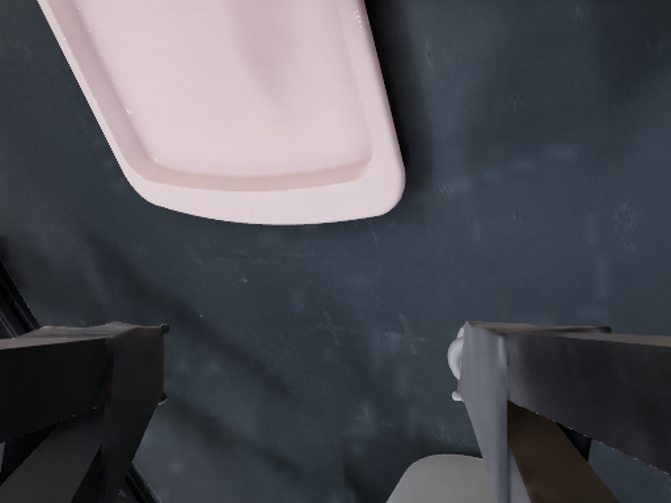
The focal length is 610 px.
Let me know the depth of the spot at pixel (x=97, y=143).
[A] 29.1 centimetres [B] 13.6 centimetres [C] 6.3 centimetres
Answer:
A
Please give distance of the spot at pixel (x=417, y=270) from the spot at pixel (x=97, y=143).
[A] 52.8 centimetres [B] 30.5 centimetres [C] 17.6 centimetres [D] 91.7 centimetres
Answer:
C
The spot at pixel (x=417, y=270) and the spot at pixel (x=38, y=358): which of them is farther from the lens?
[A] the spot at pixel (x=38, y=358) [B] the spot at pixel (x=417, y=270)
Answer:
B
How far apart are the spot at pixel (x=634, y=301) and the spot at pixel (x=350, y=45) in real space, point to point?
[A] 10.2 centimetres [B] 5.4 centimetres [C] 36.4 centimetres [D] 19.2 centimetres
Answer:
A
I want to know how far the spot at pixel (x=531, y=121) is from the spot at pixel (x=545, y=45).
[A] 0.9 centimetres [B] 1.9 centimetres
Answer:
B
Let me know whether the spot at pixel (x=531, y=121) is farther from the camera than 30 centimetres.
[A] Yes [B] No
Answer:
B
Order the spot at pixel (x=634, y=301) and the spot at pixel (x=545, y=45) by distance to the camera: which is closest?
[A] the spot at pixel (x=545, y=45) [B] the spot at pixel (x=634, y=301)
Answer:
A
